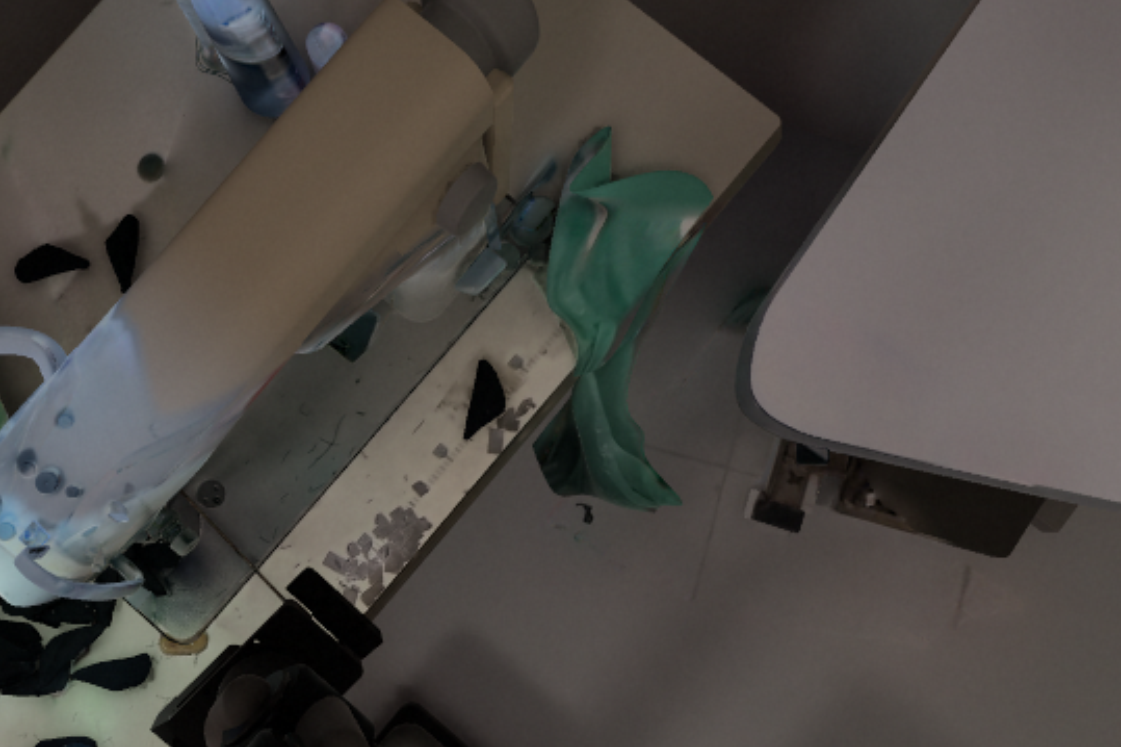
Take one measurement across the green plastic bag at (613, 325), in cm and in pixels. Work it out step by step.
Physical span: about 30.6 cm
Opposite edges: (596, 497), (629, 177)
Span in pixels = sqrt((629 - 596)^2 + (497 - 177)^2) = 322 px
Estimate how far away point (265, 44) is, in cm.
60.2
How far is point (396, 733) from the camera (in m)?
1.191
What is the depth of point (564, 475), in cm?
84.5
